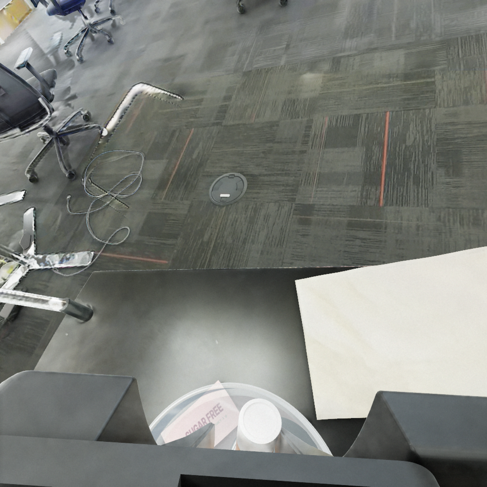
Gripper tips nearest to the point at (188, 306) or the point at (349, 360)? point at (349, 360)
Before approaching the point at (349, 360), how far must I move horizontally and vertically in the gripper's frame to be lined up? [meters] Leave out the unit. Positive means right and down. (0.074, 0.025)
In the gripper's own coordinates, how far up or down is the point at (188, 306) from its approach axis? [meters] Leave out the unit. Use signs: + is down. 0.021
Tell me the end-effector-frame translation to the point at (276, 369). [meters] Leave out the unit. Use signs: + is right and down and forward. (0.022, 0.041, 0.090)
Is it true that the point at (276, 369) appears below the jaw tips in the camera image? no
